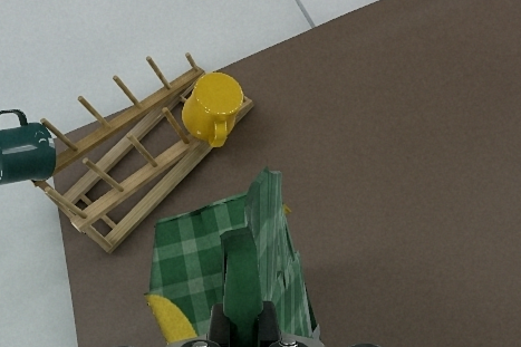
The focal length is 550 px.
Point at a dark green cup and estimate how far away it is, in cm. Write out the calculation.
Location: (36, 151)
Endpoints: (9, 109), (19, 181)
Size in pixels = √((19 - 9)² + (181 - 109)²) = 73 px
Actual size ≈ 9.0 cm
Depth = focal length × actual size / size in pixels = 550 × 9.0 / 73 = 67.8 cm
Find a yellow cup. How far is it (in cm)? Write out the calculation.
Location: (205, 114)
Endpoints: (196, 137), (230, 77)
Size in pixels = √((230 - 196)² + (137 - 77)²) = 69 px
Actual size ≈ 9.5 cm
Depth = focal length × actual size / size in pixels = 550 × 9.5 / 69 = 75.7 cm
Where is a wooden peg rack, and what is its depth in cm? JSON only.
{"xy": [96, 210], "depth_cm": 68.6}
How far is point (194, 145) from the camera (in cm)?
76.0
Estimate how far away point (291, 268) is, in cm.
40.7
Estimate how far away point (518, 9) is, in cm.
80.7
